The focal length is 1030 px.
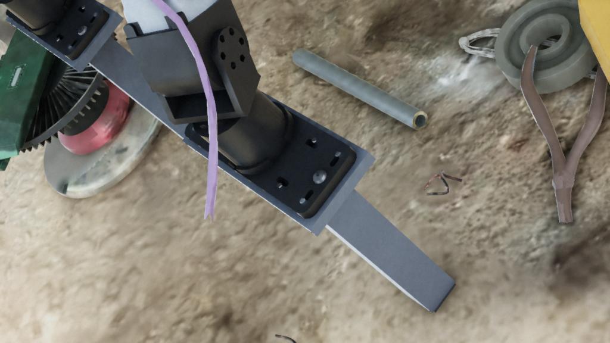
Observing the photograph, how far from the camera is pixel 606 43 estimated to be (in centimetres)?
106.0

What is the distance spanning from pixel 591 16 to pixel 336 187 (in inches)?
16.05

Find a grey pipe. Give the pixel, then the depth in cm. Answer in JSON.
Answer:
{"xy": [318, 65], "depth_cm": 137.9}

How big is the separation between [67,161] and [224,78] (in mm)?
859

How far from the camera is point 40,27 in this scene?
1218 mm

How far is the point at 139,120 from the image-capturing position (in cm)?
156.4

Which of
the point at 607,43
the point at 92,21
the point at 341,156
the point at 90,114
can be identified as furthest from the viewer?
the point at 90,114

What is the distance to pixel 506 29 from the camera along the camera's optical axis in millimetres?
1201

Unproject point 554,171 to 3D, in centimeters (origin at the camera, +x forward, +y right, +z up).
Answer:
(108.5, 26.3, 0.0)

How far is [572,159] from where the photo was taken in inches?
42.75

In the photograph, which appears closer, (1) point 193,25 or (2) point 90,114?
(1) point 193,25

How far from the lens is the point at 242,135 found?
2.799 ft

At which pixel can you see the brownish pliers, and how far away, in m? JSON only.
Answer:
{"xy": [567, 168], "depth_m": 1.081}

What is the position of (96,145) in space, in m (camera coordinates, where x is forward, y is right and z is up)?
(1.570, -0.318, 0.040)

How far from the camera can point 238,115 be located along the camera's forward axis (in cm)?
83.3

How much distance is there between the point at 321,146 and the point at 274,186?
5.2cm

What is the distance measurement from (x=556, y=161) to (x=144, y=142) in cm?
67.9

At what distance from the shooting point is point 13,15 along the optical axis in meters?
1.292

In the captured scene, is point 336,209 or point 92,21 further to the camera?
point 92,21
